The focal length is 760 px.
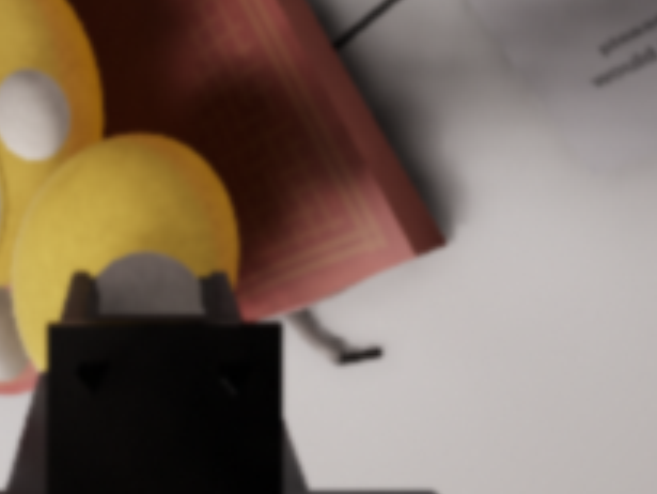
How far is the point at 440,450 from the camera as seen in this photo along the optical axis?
0.300 meters

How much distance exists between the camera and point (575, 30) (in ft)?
0.708

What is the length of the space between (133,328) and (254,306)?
0.199m

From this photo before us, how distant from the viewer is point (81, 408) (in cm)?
8.4

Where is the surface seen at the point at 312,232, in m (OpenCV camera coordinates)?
(-0.007, -0.005, 0.257)

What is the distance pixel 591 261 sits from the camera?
0.244 metres

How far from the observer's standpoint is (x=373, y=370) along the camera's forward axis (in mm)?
299

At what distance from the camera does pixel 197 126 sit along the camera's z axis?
264 mm

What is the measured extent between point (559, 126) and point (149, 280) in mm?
122

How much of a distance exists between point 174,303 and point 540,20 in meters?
0.123

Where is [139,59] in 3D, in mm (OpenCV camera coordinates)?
(-68, -68, 264)

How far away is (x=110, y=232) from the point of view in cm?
19.9

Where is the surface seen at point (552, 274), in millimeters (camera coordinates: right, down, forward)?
(63, 7, 251)

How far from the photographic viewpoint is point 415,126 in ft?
0.817

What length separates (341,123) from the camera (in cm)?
23.7
